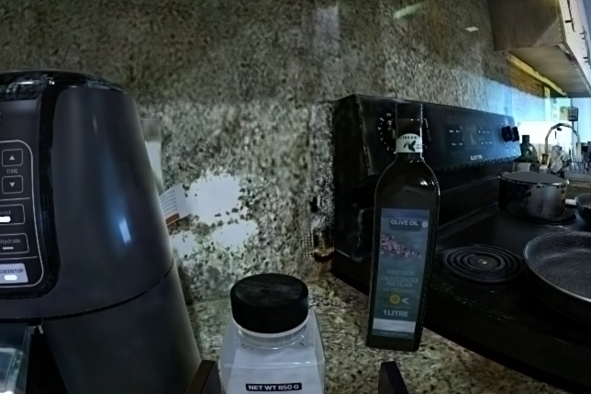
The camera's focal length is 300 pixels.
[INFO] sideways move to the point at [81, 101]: Left by 13.5 centimetres.
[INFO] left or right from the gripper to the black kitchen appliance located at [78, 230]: Left.
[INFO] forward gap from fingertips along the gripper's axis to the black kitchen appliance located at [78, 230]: 1.6 centimetres.
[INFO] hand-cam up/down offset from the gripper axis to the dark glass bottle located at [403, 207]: Up by 4.9 centimetres.
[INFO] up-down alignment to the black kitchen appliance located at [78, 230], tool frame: Up by 6.0 centimetres.
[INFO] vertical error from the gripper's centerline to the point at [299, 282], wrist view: Up by 1.1 centimetres.
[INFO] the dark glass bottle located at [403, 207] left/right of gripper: Right.
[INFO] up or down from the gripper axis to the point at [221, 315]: Down.
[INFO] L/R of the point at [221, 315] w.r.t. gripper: Left.
